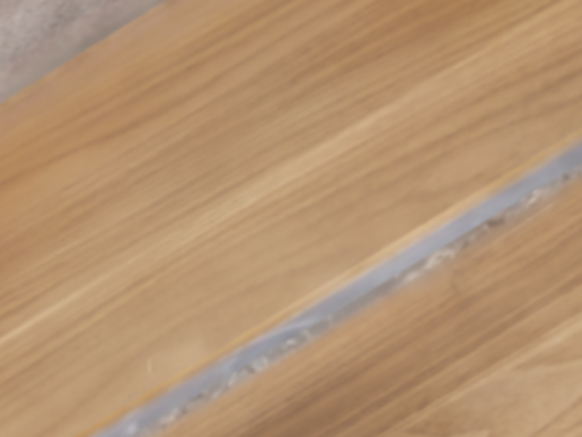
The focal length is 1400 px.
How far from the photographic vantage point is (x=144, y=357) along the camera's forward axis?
723 mm

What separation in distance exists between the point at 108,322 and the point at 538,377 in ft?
0.80

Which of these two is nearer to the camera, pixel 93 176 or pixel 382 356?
pixel 382 356

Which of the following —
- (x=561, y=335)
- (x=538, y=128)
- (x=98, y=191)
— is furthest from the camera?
(x=98, y=191)

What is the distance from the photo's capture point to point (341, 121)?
2.459 ft

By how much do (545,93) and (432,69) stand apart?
0.07m

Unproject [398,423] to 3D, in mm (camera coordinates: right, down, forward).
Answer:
(49, 93, 638)

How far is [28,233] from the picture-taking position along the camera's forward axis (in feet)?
2.65

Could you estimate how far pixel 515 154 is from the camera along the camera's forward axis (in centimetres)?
68.8

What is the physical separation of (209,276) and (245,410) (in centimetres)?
8.5

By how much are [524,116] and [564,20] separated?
0.200 feet

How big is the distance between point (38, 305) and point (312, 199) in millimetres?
168

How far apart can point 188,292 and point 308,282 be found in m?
0.07

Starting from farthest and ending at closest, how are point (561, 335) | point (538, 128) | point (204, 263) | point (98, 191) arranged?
1. point (98, 191)
2. point (204, 263)
3. point (538, 128)
4. point (561, 335)

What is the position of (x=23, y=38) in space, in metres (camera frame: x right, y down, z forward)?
(-0.171, -0.115, 0.897)

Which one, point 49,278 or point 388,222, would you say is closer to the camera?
point 388,222

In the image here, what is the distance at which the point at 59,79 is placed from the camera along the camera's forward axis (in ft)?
2.85

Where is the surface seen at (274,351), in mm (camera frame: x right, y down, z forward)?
(-8, 65, 689)

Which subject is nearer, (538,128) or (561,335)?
(561,335)

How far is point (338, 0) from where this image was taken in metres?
0.80

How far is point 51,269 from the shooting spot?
78.6 centimetres

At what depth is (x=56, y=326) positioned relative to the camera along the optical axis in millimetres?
761

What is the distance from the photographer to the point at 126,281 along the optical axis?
75.7 centimetres
